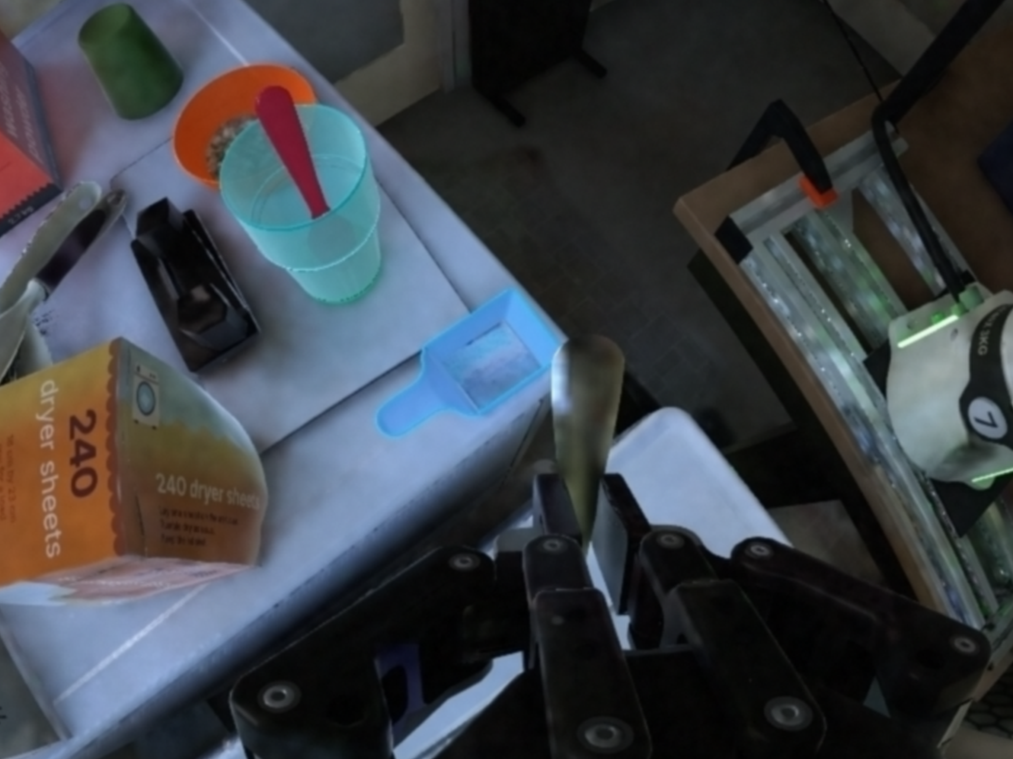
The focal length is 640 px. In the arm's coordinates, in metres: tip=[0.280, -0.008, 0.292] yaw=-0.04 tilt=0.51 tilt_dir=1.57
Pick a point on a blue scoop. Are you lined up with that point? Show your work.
Blue scoop: pixel (501, 367)
Where the gripper would land: (508, 529)
Gap right in the picture ≈ -0.008 m
Gap up in the picture ≈ 0.113 m
Picture right, in the arm's axes = (cos(yaw), sin(yaw)) = (cos(-0.04), sin(-0.04)) = (0.999, -0.040)
Picture up, in the arm's axes = (-sin(yaw), cos(yaw)) = (0.040, 0.999)
Move = gap right × picture right + gap up × picture up = -0.008 × (0.999, -0.040) + 0.113 × (0.040, 0.999) = (-0.003, 0.113) m
Target = tip + move = (0.280, -0.008) + (-0.003, 0.113) = (0.277, 0.105) m
Length of the move = √((-0.003)² + 0.113²) = 0.113 m
Lined up (within 0.02 m)? 0.113 ≥ 0.02, so no
